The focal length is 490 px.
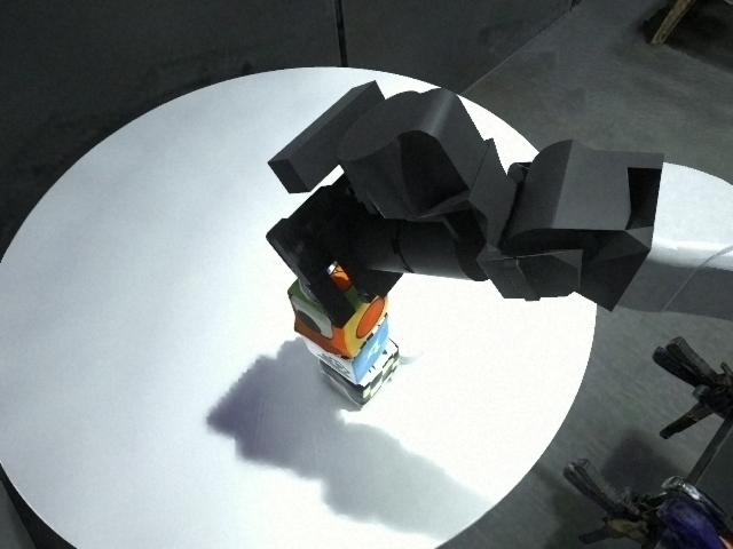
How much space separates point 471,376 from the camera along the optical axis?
687 mm

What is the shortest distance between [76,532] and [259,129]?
2.432 ft

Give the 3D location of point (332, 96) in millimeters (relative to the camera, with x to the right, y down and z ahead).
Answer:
(-72, -378, 1043)

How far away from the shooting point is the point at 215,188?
91.6 cm

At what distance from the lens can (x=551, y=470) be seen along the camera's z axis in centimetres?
129.5

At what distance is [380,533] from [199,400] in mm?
302

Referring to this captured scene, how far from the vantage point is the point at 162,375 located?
0.715m

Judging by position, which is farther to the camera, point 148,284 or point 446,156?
point 148,284

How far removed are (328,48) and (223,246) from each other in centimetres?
84.9

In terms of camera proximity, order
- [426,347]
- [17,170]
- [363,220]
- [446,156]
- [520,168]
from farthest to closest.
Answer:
[17,170]
[426,347]
[363,220]
[520,168]
[446,156]

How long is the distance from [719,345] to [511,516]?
819 mm

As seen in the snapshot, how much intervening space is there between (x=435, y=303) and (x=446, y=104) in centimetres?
52.4

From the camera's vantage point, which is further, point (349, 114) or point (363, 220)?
point (363, 220)

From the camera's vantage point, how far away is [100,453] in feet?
2.161

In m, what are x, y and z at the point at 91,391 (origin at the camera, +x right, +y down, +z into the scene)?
(-0.397, 0.169, 0.708)

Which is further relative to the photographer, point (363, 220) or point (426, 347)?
point (426, 347)

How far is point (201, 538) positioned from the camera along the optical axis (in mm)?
596

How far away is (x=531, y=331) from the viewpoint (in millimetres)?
719

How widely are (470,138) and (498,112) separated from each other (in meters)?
1.974

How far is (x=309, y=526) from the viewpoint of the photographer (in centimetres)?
59.5

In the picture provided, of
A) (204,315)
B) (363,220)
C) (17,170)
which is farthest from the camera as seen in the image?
(17,170)

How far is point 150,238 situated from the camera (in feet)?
2.817

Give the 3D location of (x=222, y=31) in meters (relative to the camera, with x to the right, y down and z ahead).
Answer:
(-0.340, -0.575, 1.162)
